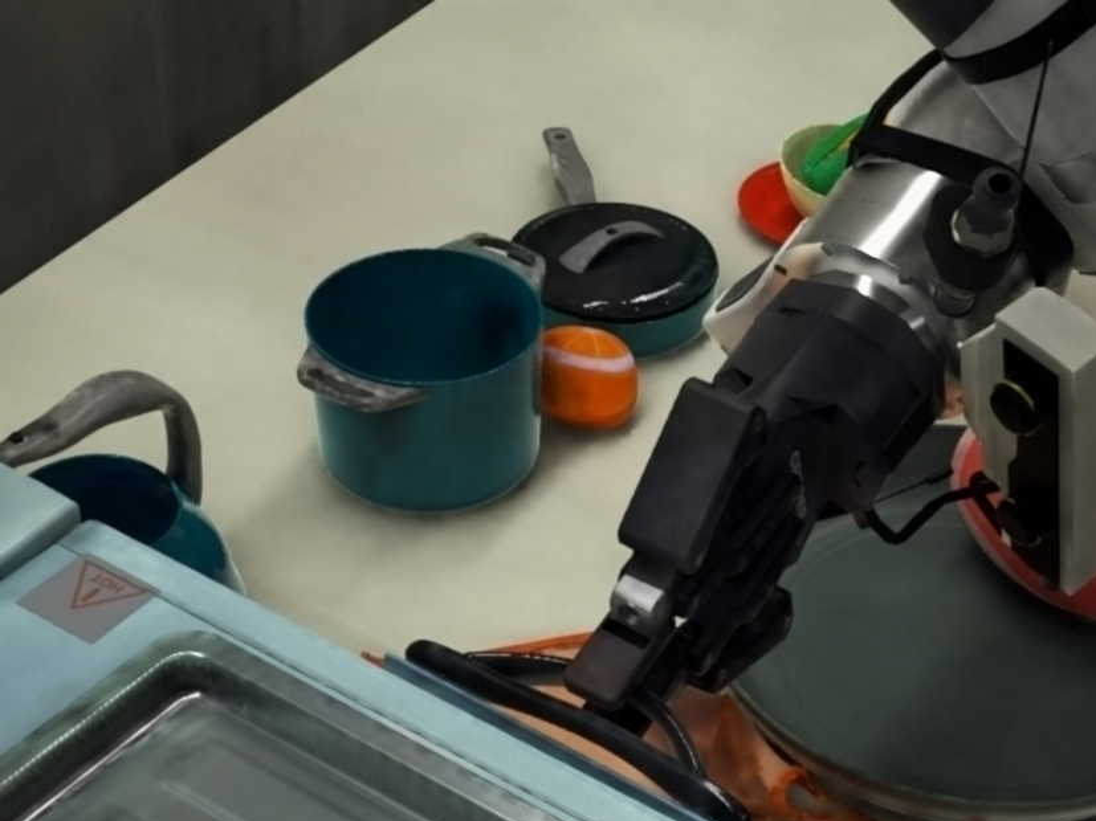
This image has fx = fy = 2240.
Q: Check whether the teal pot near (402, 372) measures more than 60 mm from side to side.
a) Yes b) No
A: a)
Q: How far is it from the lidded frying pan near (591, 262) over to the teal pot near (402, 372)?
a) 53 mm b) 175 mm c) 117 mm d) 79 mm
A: c)
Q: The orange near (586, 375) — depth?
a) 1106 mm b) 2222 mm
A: a)
